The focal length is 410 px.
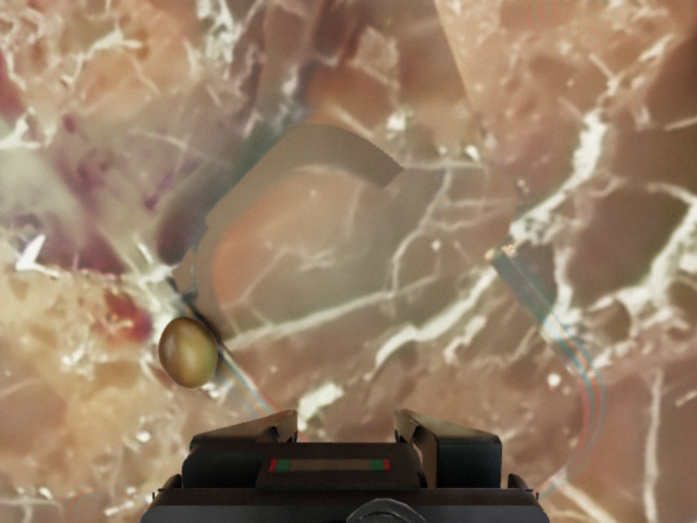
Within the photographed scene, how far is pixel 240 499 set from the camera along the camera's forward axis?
4.08 inches

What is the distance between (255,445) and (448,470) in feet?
0.20

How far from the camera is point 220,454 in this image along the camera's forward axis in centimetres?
12.2

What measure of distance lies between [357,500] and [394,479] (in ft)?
0.04

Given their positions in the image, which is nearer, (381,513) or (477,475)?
(381,513)

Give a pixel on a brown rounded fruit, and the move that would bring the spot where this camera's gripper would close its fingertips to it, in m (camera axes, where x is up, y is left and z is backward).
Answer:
(188, 340), offset (0.034, 0.095, -0.042)

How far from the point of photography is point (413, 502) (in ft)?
0.34

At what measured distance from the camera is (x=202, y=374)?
24.9 centimetres

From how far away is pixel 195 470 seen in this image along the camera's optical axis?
0.12m

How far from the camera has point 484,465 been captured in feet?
0.42

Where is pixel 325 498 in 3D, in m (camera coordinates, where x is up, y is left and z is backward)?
(-0.059, 0.006, -0.104)

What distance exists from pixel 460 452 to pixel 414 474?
2.4 cm

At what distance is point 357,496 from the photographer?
10.5 centimetres

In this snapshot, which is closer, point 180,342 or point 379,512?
point 379,512

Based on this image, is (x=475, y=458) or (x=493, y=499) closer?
(x=493, y=499)

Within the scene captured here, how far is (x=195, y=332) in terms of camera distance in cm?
24.8

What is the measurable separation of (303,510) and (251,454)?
2.7 cm

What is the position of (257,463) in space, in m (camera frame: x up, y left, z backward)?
(-0.059, 0.027, -0.122)
